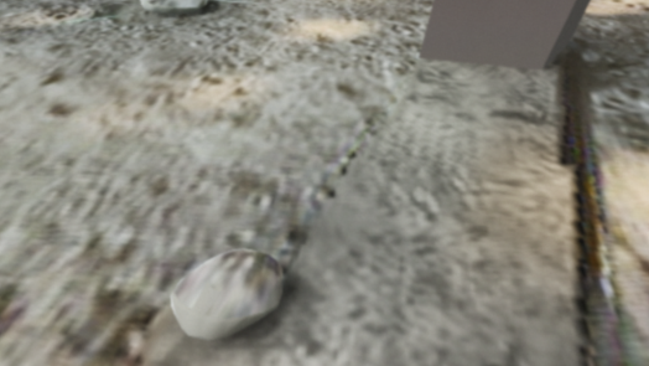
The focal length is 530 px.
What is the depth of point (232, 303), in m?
0.13
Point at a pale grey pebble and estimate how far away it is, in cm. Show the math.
Position in the image: (256, 282)
Opposite edges: (176, 318), (281, 266)
Apparent size = √((281 - 176)² + (318 - 266)²) = 117 px
Physical size ≈ 3.1 cm
Depth = focal length · physical size / apparent size = 530 · 3.1 / 117 = 14.0 cm
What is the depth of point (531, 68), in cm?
25.1
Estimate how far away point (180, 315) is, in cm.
13.4
